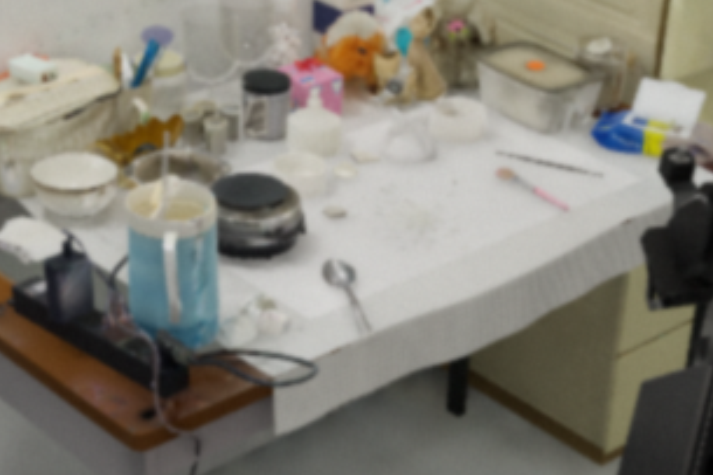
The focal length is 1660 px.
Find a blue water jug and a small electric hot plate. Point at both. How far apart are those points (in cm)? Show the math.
Blue water jug: at (183, 303), depth: about 189.0 cm
Small electric hot plate: at (267, 223), depth: about 207.1 cm
Gap in the image plane: about 13.8 cm
Depth gap = 207.1 - 189.0 = 18.1 cm
Total distance = sqrt(gap in the image plane^2 + depth gap^2) = sqrt(13.8^2 + 18.1^2) = 22.8 cm
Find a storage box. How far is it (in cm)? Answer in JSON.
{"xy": [541, 69], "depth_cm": 248.5}
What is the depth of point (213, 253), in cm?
189.4
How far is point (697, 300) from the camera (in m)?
1.50
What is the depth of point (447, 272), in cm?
211.9
